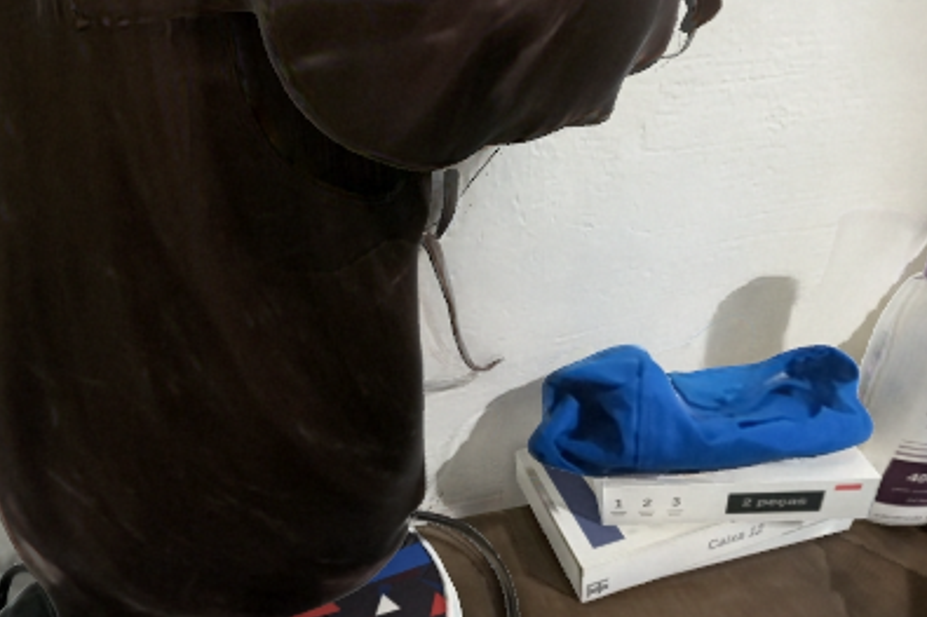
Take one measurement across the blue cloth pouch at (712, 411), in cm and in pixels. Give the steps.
True size ≈ 15.6 cm
Edges: (542, 411), (867, 411)
Size in pixels = 867 - 542 = 325 px
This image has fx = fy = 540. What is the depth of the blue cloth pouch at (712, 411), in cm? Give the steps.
Depth = focal length * true size / size in pixels = 540 * 15.6 / 325 = 25.9 cm
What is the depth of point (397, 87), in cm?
9.6
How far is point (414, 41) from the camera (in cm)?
9.1
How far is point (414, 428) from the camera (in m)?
0.19
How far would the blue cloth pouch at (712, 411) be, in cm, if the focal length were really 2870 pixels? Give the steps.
Depth = focal length * true size / size in pixels = 2870 * 15.6 / 325 = 137.8 cm
